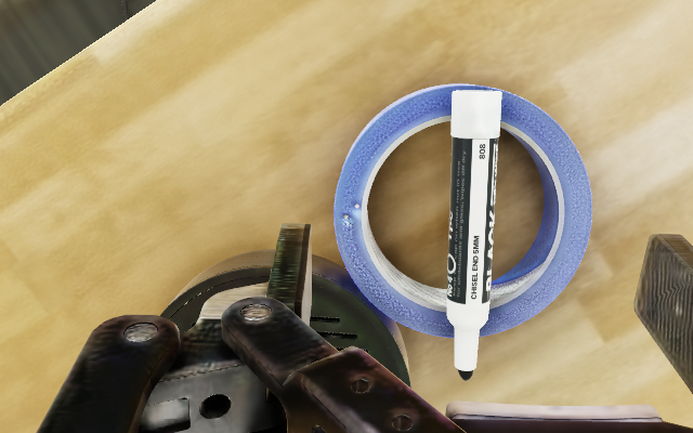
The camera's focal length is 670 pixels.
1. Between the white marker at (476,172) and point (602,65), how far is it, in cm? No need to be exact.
8
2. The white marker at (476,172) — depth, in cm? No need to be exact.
25
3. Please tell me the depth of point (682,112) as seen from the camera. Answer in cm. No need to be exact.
28
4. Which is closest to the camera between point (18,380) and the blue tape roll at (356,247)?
blue tape roll at (356,247)
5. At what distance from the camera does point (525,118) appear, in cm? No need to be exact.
26
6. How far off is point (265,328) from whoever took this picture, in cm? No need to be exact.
11
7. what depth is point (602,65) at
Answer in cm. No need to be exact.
28
